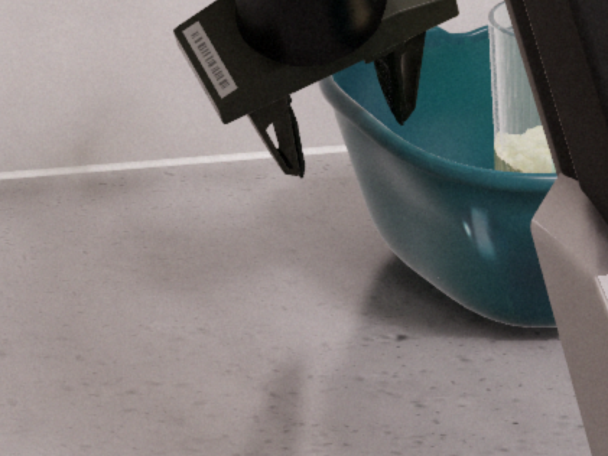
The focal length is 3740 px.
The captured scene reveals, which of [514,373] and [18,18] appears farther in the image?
[18,18]

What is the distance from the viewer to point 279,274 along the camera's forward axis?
62.04 inches

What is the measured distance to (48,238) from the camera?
161.7 centimetres

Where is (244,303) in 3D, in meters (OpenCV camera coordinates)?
(-0.024, 0.031, 1.544)

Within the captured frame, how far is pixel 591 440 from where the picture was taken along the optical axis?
1.079 metres

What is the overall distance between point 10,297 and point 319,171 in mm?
208

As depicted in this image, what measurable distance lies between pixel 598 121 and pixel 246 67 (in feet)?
1.357

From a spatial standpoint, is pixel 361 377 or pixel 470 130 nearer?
pixel 361 377

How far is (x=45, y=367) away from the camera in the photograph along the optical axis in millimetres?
1477

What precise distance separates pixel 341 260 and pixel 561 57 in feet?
1.611

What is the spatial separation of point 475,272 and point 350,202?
0.176m

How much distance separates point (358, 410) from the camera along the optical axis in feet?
4.712

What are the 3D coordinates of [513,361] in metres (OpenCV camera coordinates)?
(0.083, 0.053, 1.484)

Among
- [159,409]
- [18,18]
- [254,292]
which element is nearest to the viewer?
[159,409]

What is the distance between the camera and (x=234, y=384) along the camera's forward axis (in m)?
1.461

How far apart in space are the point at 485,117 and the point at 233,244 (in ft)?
0.424

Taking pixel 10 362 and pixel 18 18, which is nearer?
pixel 10 362

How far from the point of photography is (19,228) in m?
1.629

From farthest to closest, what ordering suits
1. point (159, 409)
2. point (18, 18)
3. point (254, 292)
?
point (18, 18), point (254, 292), point (159, 409)

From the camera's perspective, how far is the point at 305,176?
1.695 meters

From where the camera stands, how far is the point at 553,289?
3.595ft

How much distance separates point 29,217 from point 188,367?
7.53 inches

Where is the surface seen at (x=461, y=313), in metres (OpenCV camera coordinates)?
(0.065, 0.035, 1.534)
